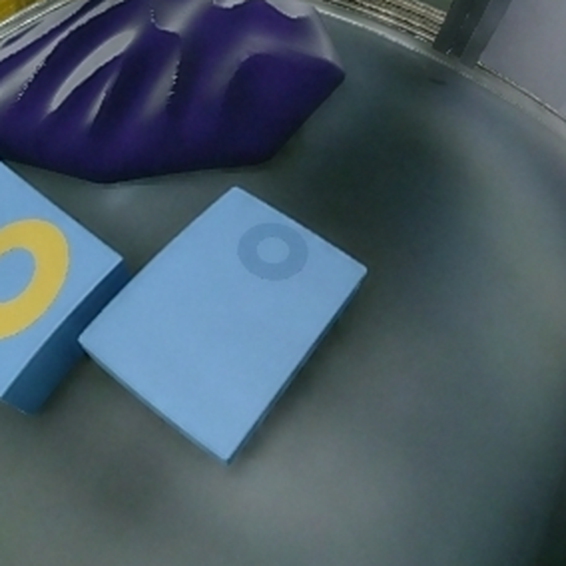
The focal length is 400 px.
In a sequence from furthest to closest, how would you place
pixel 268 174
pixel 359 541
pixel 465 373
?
1. pixel 268 174
2. pixel 465 373
3. pixel 359 541

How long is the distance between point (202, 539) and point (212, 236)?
70 mm

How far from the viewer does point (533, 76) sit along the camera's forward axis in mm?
206

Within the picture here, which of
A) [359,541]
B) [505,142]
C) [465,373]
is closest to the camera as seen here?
[359,541]

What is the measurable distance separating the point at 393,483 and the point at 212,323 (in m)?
0.056

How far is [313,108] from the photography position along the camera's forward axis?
14.6 centimetres

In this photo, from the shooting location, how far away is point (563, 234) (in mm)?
139

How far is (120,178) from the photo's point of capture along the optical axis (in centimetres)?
11.6

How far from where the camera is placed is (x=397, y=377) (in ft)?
0.316

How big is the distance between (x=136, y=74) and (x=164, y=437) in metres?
0.141

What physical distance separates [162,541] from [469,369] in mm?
91

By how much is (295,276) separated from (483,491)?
73 mm

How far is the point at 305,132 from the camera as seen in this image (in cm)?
14.2

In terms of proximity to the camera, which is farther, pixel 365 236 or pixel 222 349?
pixel 365 236

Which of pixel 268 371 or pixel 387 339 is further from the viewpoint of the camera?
pixel 387 339

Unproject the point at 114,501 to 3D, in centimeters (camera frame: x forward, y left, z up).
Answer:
(7.3, 3.9, -4.7)

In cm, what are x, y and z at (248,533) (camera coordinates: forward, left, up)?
(7.3, 0.9, -5.4)

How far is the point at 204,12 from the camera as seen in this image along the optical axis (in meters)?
0.181

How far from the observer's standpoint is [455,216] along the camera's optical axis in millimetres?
130

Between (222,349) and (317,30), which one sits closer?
(222,349)

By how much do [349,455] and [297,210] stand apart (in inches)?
2.87

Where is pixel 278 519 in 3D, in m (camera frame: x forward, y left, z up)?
(0.076, 0.002, -0.051)

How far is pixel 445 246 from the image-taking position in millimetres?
122
